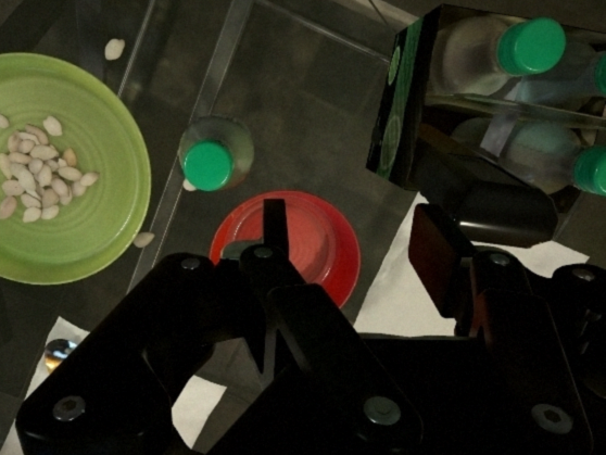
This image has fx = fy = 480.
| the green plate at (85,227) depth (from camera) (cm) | 41 |
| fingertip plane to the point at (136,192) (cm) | 22 |
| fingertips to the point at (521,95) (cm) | 20 |
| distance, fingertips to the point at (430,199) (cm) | 12 |
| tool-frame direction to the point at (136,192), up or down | down |
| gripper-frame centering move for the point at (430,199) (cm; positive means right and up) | (7, -3) |
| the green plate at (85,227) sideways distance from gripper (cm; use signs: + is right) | -18 |
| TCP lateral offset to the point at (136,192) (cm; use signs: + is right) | -14 |
